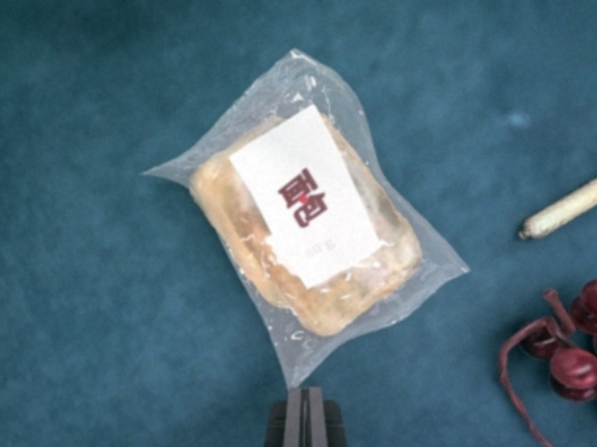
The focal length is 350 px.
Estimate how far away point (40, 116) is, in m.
0.21
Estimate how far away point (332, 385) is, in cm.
20.4
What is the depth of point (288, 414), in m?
0.13
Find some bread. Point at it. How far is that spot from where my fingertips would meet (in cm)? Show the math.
Where the fingertips would meet: at (305, 417), depth ≈ 14.3 cm
Bread: at (357, 250), depth ≈ 15.4 cm
Forward = object depth - fingertip depth = 15.4 - 14.3 = 1.1 cm
Right of the fingertips ≈ 2.3 cm
Down from the fingertips ≈ -6.8 cm
Total distance = √(forward² + right² + down²) = √(1.1² + 2.3² + (-6.8)²) = 7.3 cm
